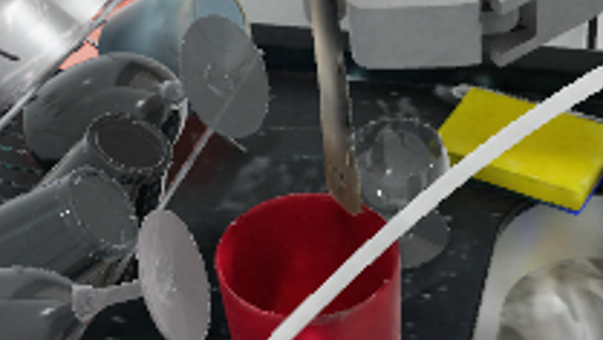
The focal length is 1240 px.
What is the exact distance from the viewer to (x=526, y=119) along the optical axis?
465 mm

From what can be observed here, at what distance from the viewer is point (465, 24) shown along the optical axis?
19.27 inches

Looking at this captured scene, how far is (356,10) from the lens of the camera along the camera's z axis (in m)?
0.489

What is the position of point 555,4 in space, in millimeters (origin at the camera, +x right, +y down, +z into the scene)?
(99, -65, 497)

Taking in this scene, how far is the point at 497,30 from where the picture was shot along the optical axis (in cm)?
50.0

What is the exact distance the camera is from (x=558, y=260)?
34.66 inches

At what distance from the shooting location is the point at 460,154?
84.6 cm

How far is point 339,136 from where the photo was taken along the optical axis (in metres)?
0.562

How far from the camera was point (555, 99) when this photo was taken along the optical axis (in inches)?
17.96

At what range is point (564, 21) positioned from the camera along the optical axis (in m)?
0.508

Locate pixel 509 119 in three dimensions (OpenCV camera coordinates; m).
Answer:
(0.141, -0.035, 0.872)
